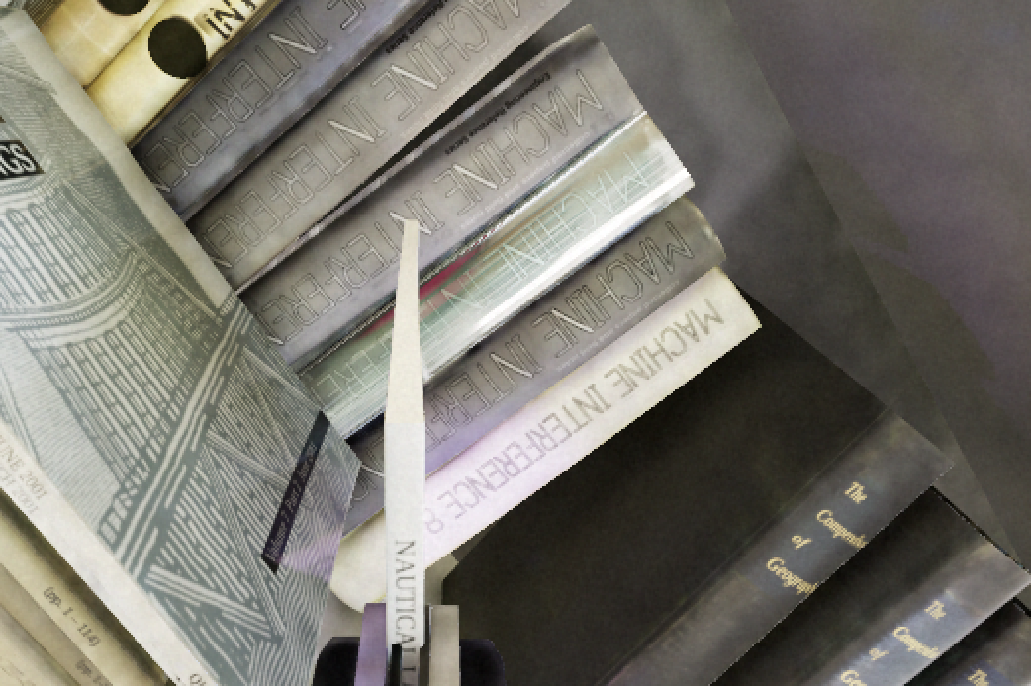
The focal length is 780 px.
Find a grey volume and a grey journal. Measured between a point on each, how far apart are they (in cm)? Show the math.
Grey volume: pixel (252, 212), depth ≈ 34.8 cm
Grey journal: pixel (143, 481), depth ≈ 21.4 cm
Gap in the image plane ≈ 8.9 cm
Depth gap = 34.8 − 21.4 = 13.4 cm
Distance = √(gap in the image plane² + depth gap²) = √(8.9² + 13.4²) = 16.1 cm
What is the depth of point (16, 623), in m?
0.21
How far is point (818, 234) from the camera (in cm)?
51.4
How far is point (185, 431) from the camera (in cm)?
24.8
